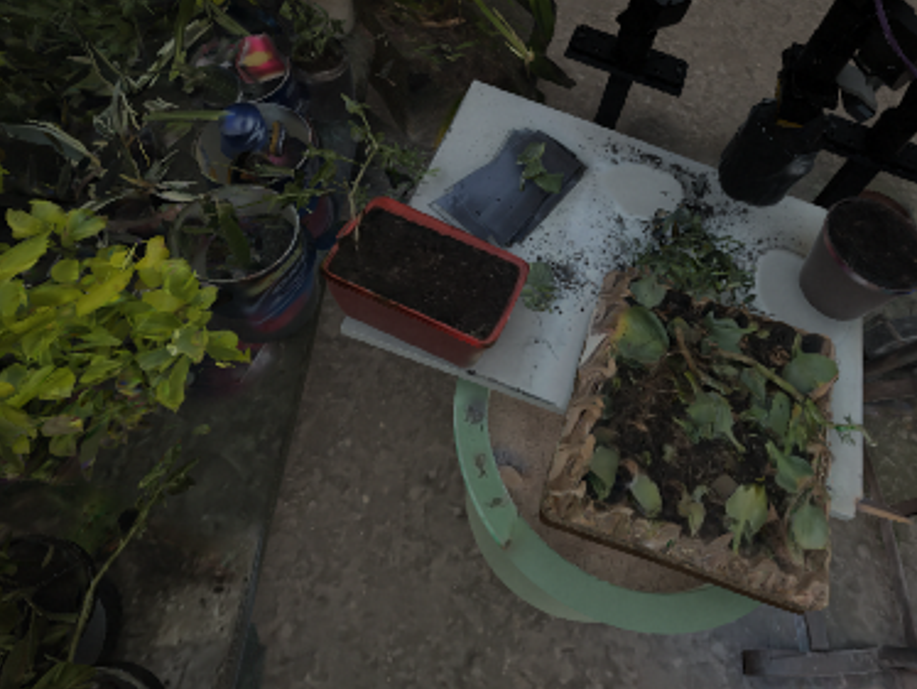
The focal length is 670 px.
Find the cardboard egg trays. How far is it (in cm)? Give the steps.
Position in the image: (650, 400)
Opposite edges: (571, 394), (825, 478)
Apparent size = sqrt((825 - 571)^2 + (478 - 394)^2) = 268 px
Real size ≈ 29.8 cm
Depth = focal length * real size / apparent size = 670 * 29.8 / 268 = 74.5 cm
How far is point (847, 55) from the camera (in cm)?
82.6
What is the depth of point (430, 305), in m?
0.731
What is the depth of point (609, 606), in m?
0.707
